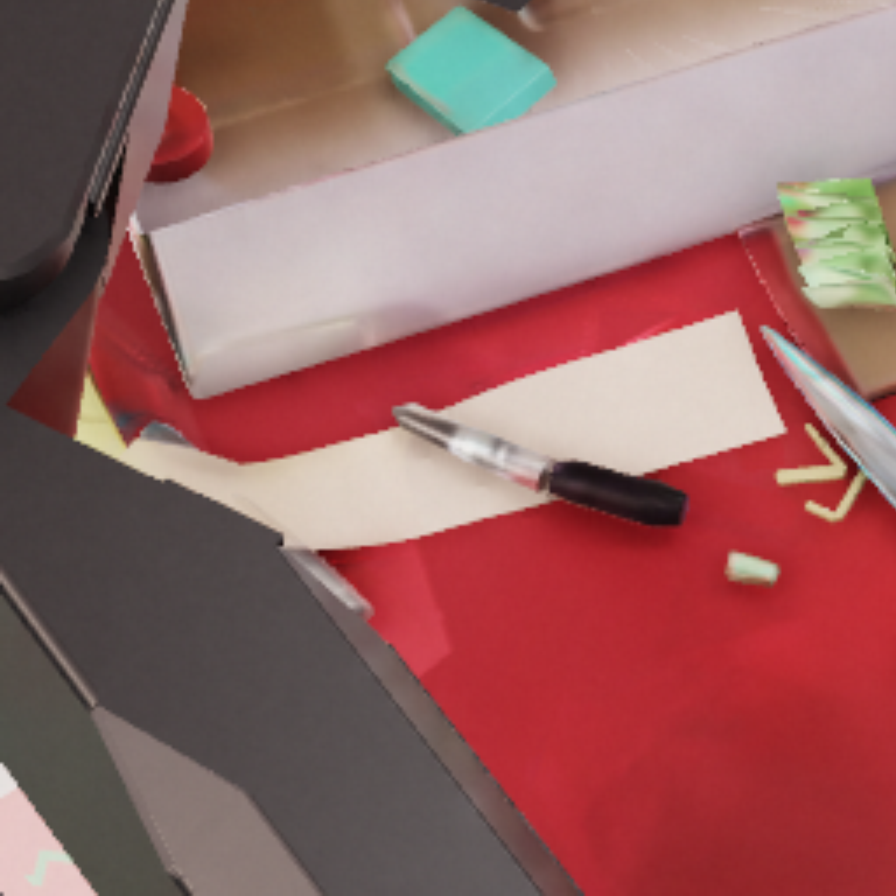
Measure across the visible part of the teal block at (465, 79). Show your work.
True size ≈ 4.1 cm
Edges: (430, 115), (507, 38)
Size in the image = √((507 − 430)² + (115 − 38)²) = 109 px
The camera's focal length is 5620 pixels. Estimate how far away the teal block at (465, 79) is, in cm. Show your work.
Distance from the camera = focal length × true size / size in the image = 5620 × 4.1 / 109 = 211.4 cm
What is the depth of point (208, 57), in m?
1.996
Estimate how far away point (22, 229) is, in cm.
152.4
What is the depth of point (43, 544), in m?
1.480
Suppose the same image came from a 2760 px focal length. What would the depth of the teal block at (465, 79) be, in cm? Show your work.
Distance from the camera = focal length × true size / size in the image = 2760 × 4.1 / 109 = 103.8 cm
